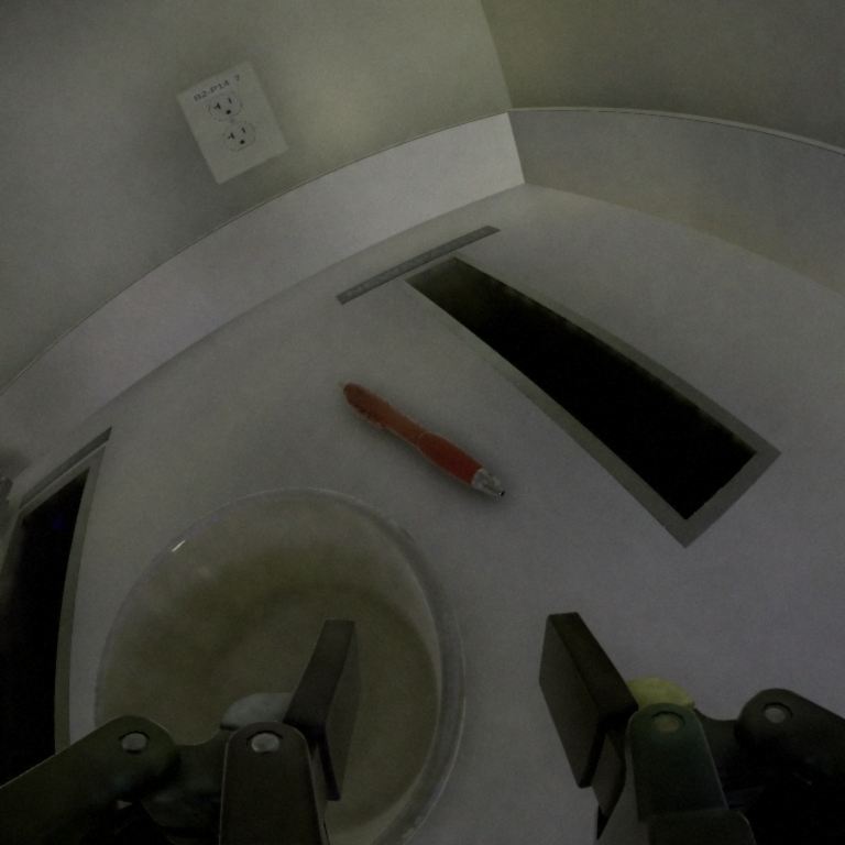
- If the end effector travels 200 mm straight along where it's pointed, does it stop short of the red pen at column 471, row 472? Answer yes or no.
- no
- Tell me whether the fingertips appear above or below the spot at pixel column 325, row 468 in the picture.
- In the picture, the fingertips are below the spot at pixel column 325, row 468.
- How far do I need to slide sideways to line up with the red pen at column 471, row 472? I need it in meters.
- Just about 0.014 m to the right.
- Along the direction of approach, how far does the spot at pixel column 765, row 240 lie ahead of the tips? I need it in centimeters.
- About 16.1 cm along the axis.
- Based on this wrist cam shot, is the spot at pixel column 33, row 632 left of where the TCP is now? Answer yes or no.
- yes
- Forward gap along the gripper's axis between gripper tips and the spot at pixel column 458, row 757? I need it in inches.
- Approx. 0.7 in.
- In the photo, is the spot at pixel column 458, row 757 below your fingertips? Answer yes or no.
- Yes.
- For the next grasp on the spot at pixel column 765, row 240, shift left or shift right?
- Right for the spot at pixel column 765, row 240.
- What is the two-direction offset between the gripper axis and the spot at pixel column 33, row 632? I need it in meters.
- Move 0.381 m to the left and 0.159 m down.
